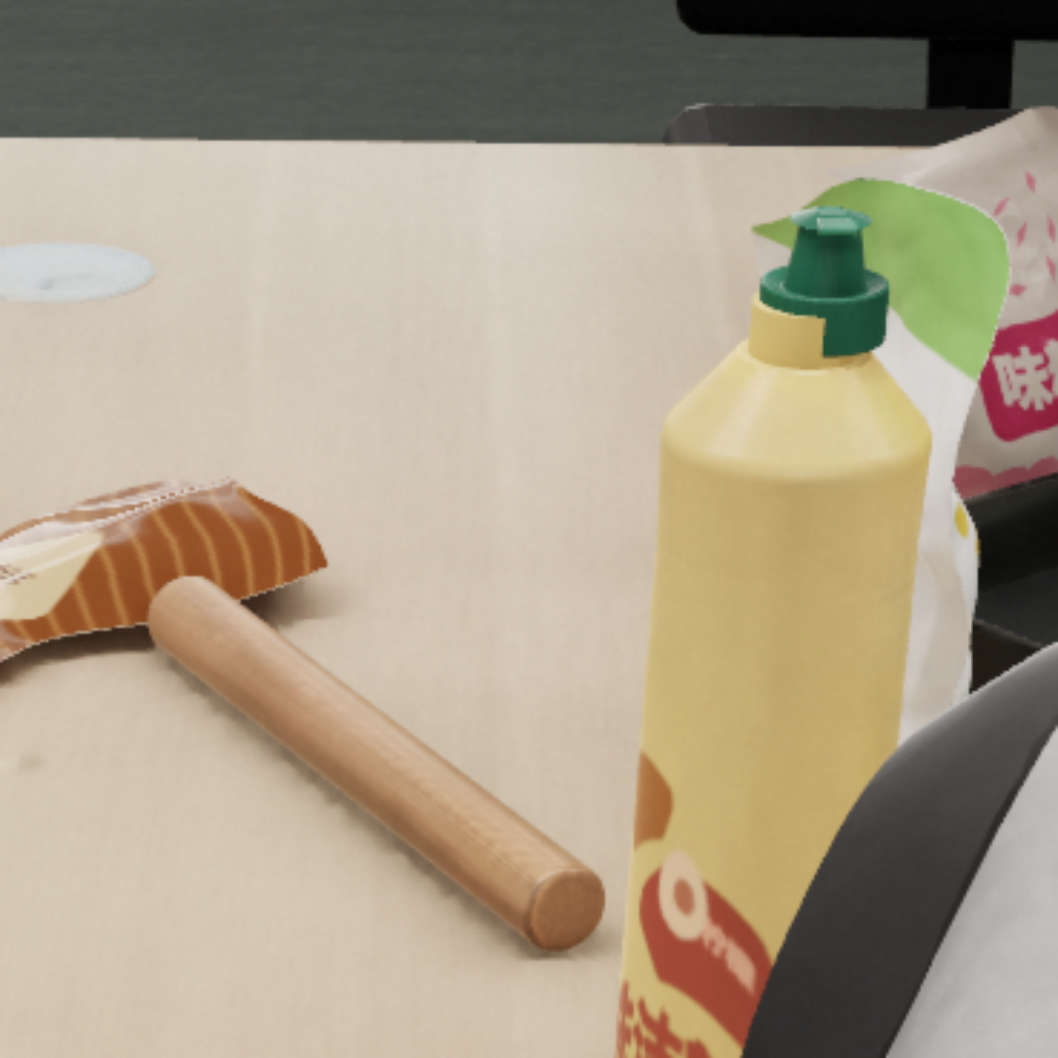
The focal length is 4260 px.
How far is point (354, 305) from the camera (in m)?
1.654
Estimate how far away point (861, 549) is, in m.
0.963
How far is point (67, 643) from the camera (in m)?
1.316
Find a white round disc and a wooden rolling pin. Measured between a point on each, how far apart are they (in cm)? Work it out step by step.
White round disc: pixel (98, 276), depth ~ 166.5 cm
Wooden rolling pin: pixel (207, 615), depth ~ 128.2 cm
Difference across the image ~ 16.2 cm
Depth difference = 166.5 - 128.2 = 38.3 cm
Total distance = sqrt(difference across the image**2 + depth difference**2) = sqrt(16.2**2 + 38.3**2) = 41.6 cm
